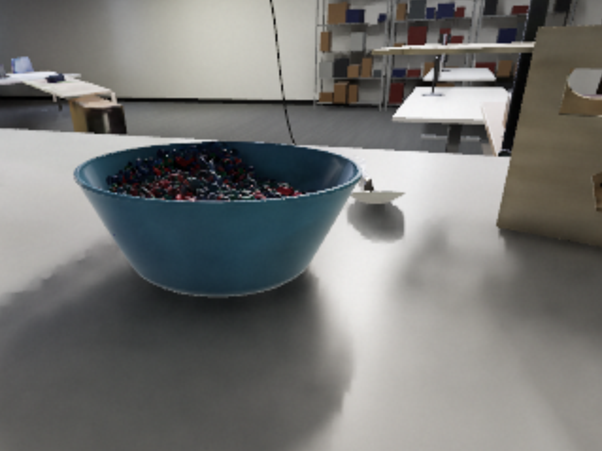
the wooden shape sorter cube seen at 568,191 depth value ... 0.328 meters
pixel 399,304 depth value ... 0.256 meters
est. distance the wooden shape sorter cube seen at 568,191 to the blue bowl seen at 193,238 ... 0.268 meters
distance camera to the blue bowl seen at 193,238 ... 0.205 meters
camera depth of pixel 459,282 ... 0.281 meters
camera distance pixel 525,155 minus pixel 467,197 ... -0.096 meters
